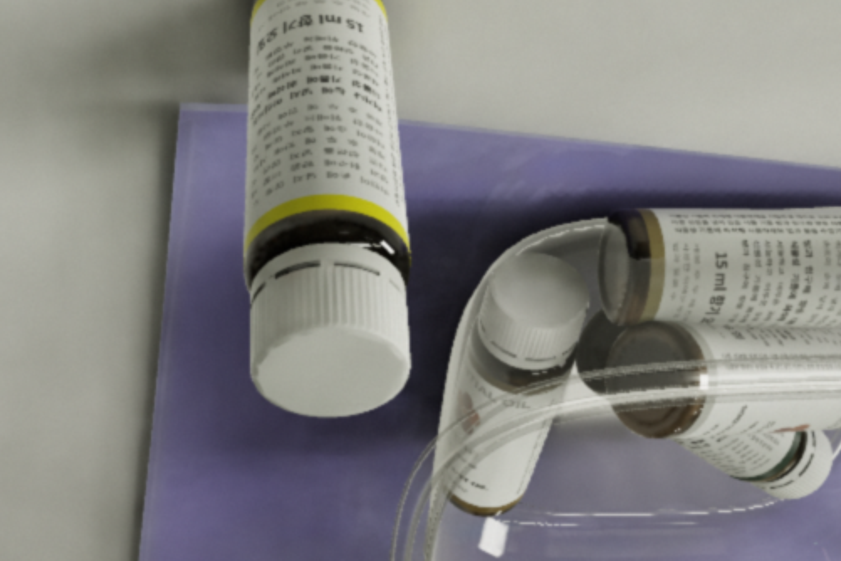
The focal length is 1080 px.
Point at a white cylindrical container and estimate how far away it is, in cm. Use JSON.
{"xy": [294, 157], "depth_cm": 15.2}
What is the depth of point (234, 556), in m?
0.351
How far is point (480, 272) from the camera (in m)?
0.244
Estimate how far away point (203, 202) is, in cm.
22.2
